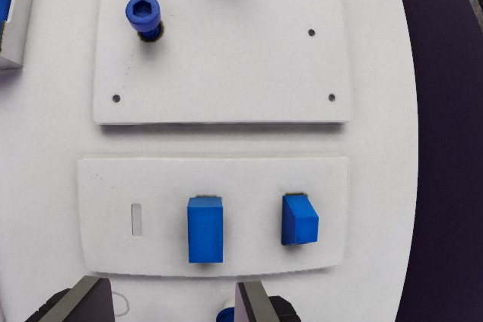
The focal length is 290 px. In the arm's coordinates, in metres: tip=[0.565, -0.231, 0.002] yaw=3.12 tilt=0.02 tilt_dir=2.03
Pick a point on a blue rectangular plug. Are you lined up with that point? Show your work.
Blue rectangular plug: pixel (209, 227)
Where the gripper would land: (179, 262)
Offset right in the picture ≈ 0.012 m
Offset up in the picture ≈ 0.020 m
Picture right, in the arm's axes = (cos(yaw), sin(yaw)) = (cos(3.12), sin(3.12)) = (-1.000, 0.022)
Picture up, in the arm's axes = (-sin(yaw), cos(yaw)) = (-0.022, -1.000)
Move = offset right * picture right + offset up * picture up = 0.012 * (-1.000, 0.022) + 0.020 * (-0.022, -1.000) = (-0.012, -0.020) m
Target = tip + move = (0.565, -0.231) + (-0.012, -0.020) = (0.553, -0.251) m
Length of the move = sqrt((-0.012)^2 + (-0.020)^2) = 0.023 m
Lined up (within 0.02 m)? 0.023 >= 0.02, so no
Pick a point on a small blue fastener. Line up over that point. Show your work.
Small blue fastener: pixel (136, 14)
Where the gripper would land: (179, 262)
Offset right in the picture ≈ -0.015 m
Offset up in the picture ≈ 0.098 m
Picture right, in the arm's axes = (cos(yaw), sin(yaw)) = (cos(3.12), sin(3.12)) = (-1.000, 0.022)
Picture up, in the arm's axes = (-sin(yaw), cos(yaw)) = (-0.022, -1.000)
Move = offset right * picture right + offset up * picture up = -0.015 * (-1.000, 0.022) + 0.098 * (-0.022, -1.000) = (0.013, -0.098) m
Target = tip + move = (0.565, -0.231) + (0.013, -0.098) = (0.578, -0.329) m
Length of the move = sqrt(0.013^2 + (-0.098)^2) = 0.099 m
Lined up already (within 0.02 m)? 0.099 >= 0.02, so no
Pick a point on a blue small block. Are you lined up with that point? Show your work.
Blue small block: pixel (304, 217)
Where the gripper would land: (179, 262)
Offset right in the picture ≈ 0.047 m
Offset up in the picture ≈ 0.023 m
Picture right, in the arm's axes = (cos(yaw), sin(yaw)) = (cos(3.12), sin(3.12)) = (-1.000, 0.022)
Picture up, in the arm's axes = (-sin(yaw), cos(yaw)) = (-0.022, -1.000)
Move = offset right * picture right + offset up * picture up = 0.047 * (-1.000, 0.022) + 0.023 * (-0.022, -1.000) = (-0.048, -0.022) m
Target = tip + move = (0.565, -0.231) + (-0.048, -0.022) = (0.517, -0.253) m
Length of the move = sqrt((-0.048)^2 + (-0.022)^2) = 0.053 m
Lined up (within 0.02 m)? 0.053 >= 0.02, so no
